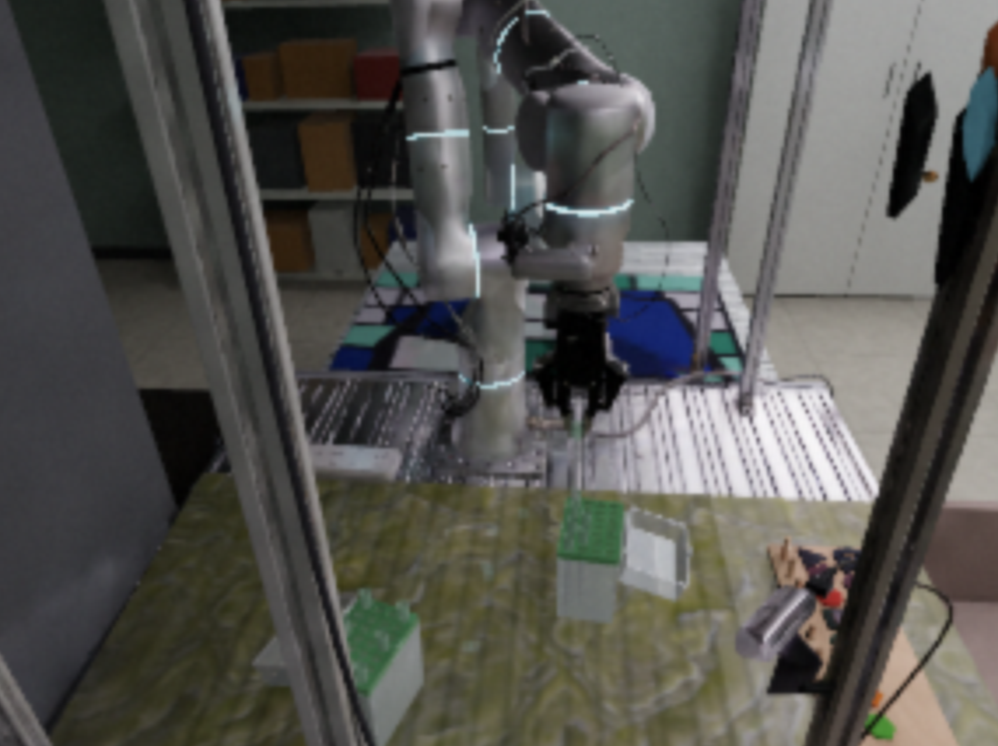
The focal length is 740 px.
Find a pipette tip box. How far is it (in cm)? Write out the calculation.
Pixel: (656, 541)
Endpoints: (556, 556), (689, 570)
Span in the image = √((689 - 556)² + (570 - 556)²) = 134 px
Actual span ≈ 19.6 cm
Depth = focal length × actual span / span in the image = 740 × 19.6 / 134 = 108.2 cm
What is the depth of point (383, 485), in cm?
137.2
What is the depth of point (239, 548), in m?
1.243
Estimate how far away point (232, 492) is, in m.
1.368
